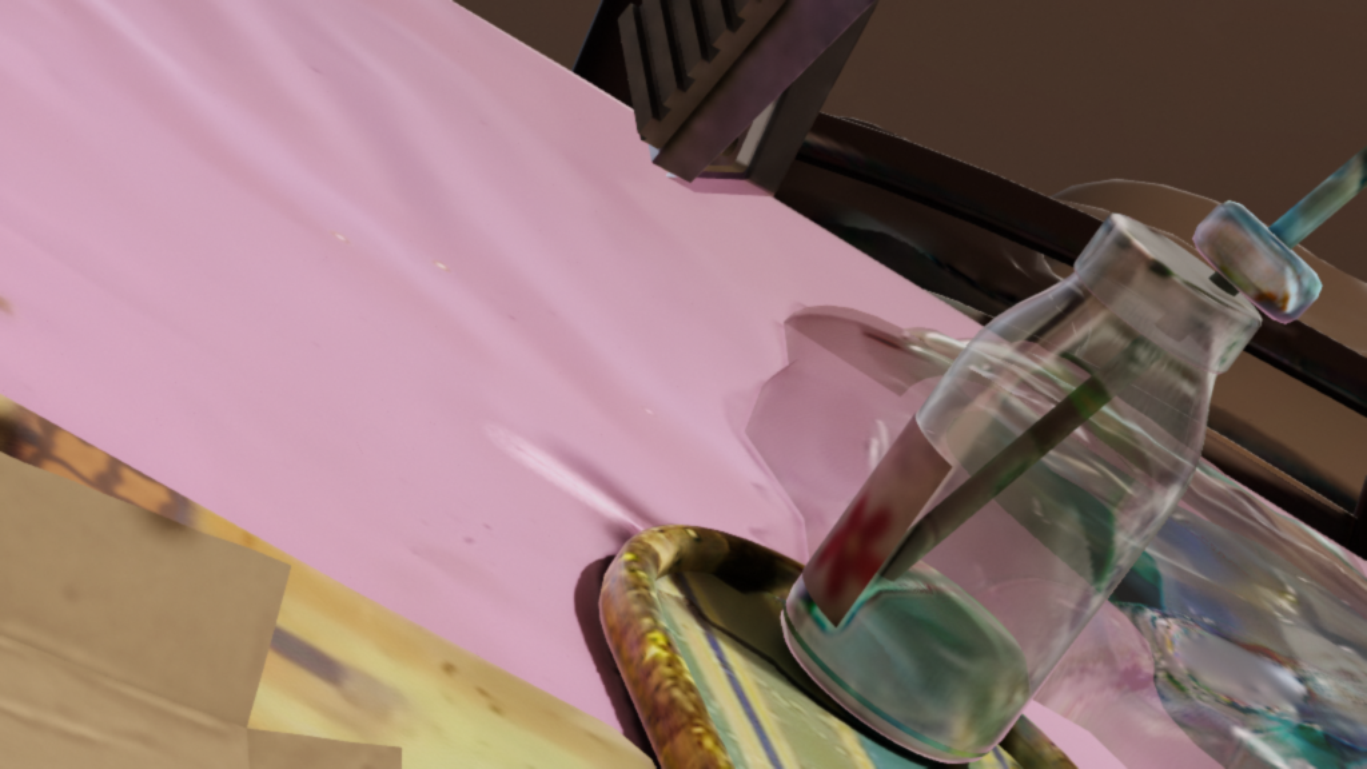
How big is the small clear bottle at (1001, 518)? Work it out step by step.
Physical span ≈ 10.0 cm
Endpoints: (854, 715), (1197, 257)
Span in the image = sqrt((1197 - 854)^2 + (715 - 257)^2) = 572 px
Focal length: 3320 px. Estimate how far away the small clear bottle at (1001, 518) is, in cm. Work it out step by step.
Depth = focal length * physical span / span in the image = 3320 * 10.0 / 572 = 58.0 cm
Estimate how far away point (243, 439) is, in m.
0.543
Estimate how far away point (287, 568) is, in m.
0.438
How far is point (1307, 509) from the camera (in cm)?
119.7
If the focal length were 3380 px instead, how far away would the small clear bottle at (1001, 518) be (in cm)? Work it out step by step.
Depth = focal length * physical span / span in the image = 3380 * 10.0 / 572 = 59.1 cm
